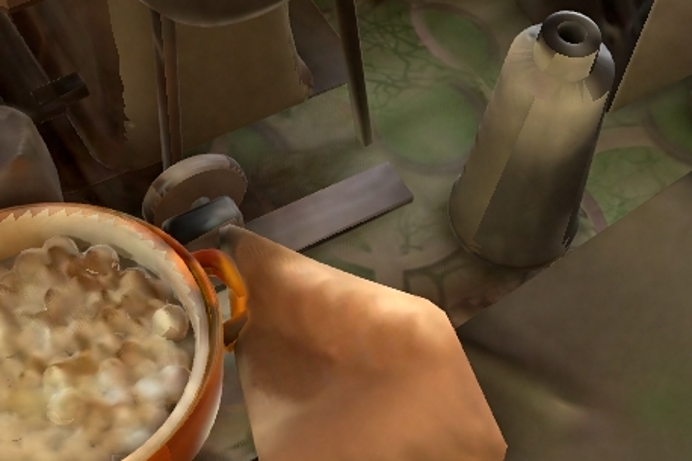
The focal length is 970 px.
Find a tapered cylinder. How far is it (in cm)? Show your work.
Pixel: (529, 121)
Endpoints: (482, 118), (590, 163)
Size in pixels = sqrt((590 - 482)^2 + (163 - 118)^2) = 117 px
Physical size ≈ 5.1 cm
Distance from the camera = focal length * physical size / size in pixels = 970 * 5.1 / 117 = 42.3 cm
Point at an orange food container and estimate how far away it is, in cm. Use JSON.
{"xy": [182, 440], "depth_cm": 35.4}
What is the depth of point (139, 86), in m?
0.43
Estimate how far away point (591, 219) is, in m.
0.49
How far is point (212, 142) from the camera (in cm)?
48.5
